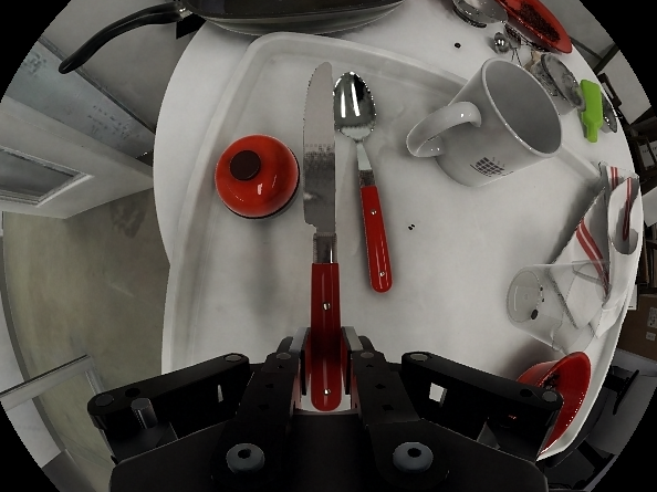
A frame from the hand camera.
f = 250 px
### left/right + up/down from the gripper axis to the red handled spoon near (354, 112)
0.026 metres to the right, 0.173 metres up.

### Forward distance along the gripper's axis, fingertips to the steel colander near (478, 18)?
Roughly 0.060 metres.

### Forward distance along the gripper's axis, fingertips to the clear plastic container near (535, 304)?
Roughly 0.023 metres.

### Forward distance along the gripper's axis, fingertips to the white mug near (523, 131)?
Roughly 0.024 metres.

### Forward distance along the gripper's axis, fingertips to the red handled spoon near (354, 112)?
Roughly 0.071 metres.

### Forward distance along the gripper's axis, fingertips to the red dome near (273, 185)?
Roughly 0.038 metres.

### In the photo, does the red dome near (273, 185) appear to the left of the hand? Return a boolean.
true

